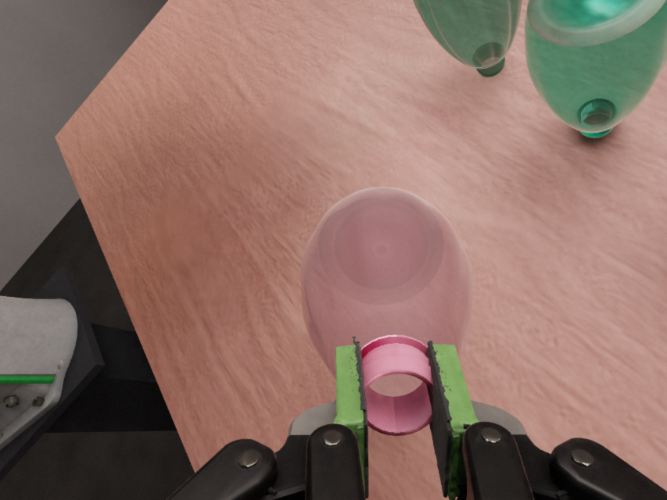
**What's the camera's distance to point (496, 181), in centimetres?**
37.3

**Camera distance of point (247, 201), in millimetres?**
523

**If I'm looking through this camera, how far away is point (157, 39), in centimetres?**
77.2

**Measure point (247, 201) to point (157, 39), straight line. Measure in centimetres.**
44.1

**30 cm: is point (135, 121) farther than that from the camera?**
Yes.

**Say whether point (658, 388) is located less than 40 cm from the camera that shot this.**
Yes.

